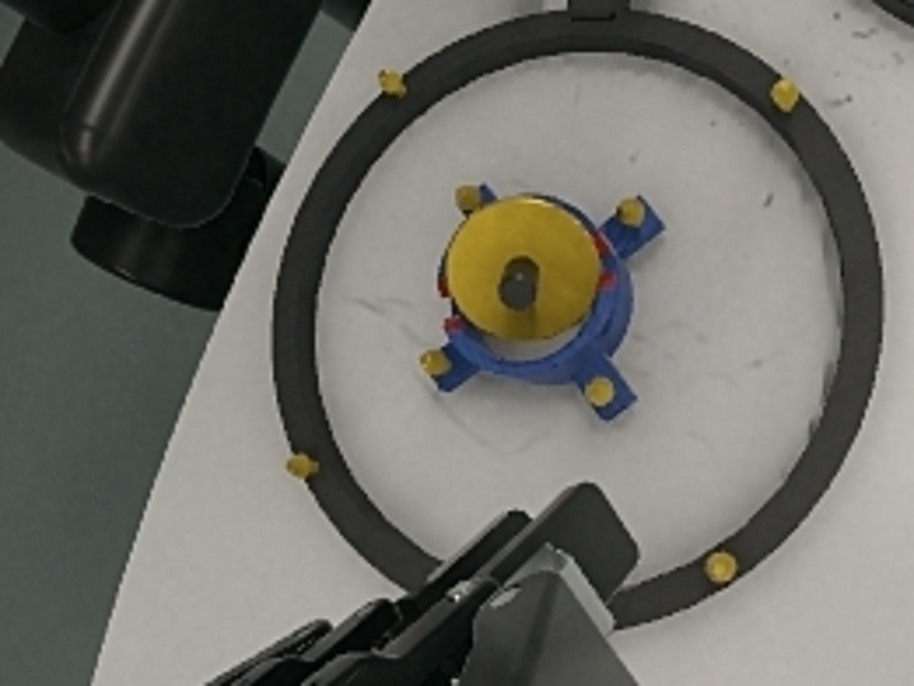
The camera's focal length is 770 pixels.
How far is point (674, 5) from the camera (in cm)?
29.7
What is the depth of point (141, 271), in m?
0.419
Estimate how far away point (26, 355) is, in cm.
141.5
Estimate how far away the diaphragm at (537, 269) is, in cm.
24.7
